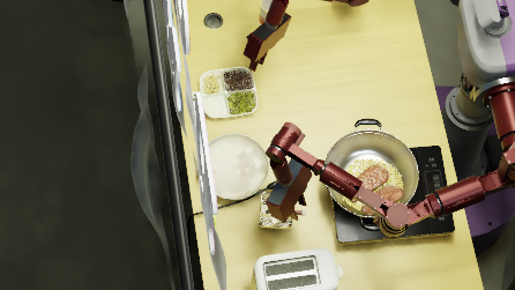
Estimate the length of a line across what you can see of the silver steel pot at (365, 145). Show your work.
Physical size ≈ 25.4 cm
Opposite edges: (341, 137), (419, 177)
Size in the image = √((419 - 341)² + (177 - 137)²) = 88 px
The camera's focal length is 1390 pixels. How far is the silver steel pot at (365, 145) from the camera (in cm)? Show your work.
Distance = focal length × physical size / size in the image = 1390 × 25.4 / 88 = 401.2 cm
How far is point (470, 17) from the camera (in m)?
3.841
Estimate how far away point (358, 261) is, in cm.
403.7
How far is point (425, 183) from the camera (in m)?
4.121
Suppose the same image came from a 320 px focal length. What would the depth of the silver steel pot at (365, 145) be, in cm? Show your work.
Distance = focal length × physical size / size in the image = 320 × 25.4 / 88 = 92.4 cm
